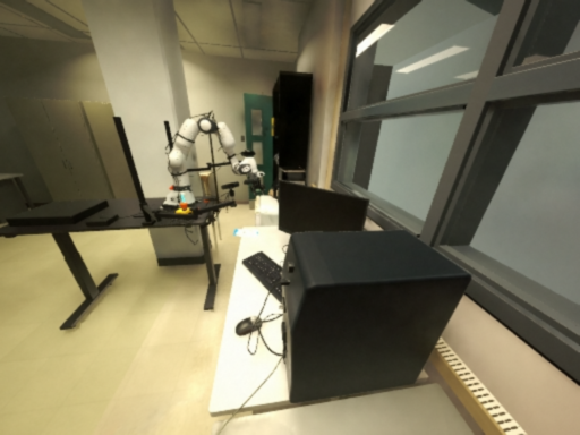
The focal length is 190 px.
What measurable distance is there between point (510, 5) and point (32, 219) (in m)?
2.335

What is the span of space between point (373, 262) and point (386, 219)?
1.781ft

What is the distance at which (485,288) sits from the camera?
1.759 ft

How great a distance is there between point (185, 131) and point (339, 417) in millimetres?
1654

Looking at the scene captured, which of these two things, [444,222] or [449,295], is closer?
[449,295]

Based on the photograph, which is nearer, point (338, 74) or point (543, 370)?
point (543, 370)

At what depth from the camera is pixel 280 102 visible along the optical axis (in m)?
1.792

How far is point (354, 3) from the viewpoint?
4.039 ft

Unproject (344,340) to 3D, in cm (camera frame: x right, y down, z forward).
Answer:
(14.4, 32.2, 50.1)

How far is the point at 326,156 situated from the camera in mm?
1652

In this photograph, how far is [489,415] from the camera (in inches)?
19.42

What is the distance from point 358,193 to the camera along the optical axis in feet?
4.291

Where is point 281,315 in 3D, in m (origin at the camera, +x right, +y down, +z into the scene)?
(-0.040, 0.456, 0.891)

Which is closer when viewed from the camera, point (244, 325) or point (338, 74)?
point (244, 325)

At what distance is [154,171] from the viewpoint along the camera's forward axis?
6.020 feet

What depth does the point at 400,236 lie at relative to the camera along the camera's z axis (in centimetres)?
63.0

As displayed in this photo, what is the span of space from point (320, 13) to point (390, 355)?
2.316 m
